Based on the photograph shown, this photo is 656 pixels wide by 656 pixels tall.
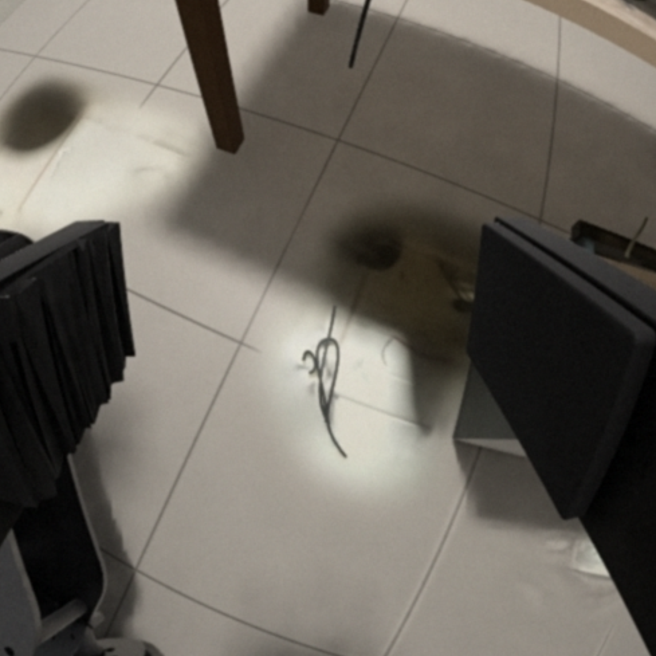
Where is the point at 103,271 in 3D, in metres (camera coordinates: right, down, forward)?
(-0.038, -0.009, 0.070)

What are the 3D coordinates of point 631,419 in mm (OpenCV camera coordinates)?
(33, 11, 42)

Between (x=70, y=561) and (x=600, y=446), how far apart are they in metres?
0.592

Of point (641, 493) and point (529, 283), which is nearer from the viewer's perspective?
point (641, 493)

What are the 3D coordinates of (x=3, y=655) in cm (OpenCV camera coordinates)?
(-29.1, 33.1, 27.5)

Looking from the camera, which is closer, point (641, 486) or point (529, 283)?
point (641, 486)

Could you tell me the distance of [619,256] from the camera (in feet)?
1.351

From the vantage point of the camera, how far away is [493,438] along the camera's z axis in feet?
1.663

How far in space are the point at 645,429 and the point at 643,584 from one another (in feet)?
0.057

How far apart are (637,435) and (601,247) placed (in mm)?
451

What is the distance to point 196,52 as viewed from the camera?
1.673 ft

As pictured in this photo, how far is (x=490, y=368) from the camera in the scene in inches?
3.02

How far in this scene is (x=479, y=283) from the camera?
0.081m

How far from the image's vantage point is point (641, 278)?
1.432 feet

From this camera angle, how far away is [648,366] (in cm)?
3.9

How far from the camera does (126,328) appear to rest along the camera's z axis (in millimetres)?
81

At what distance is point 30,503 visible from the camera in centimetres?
4.7

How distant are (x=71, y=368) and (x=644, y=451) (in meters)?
0.074

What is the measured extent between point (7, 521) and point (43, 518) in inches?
21.77

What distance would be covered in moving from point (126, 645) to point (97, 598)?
0.509 ft
